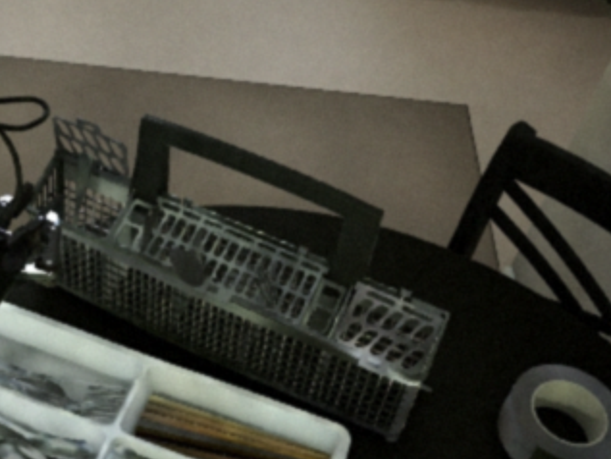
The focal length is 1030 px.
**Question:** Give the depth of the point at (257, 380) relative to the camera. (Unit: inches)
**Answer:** 44.7 in

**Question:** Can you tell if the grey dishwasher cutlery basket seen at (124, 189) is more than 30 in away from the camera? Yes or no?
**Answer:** yes

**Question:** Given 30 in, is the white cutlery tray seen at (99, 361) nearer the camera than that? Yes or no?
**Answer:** no

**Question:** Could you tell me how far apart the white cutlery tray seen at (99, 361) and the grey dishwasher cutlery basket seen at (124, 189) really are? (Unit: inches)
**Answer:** 7.3 in

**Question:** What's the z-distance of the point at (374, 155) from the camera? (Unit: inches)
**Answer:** 98.7 in

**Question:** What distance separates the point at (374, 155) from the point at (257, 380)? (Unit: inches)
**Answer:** 56.4 in

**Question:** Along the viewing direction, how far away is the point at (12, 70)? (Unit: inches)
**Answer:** 98.5 in

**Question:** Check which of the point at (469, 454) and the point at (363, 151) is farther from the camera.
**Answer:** the point at (363, 151)

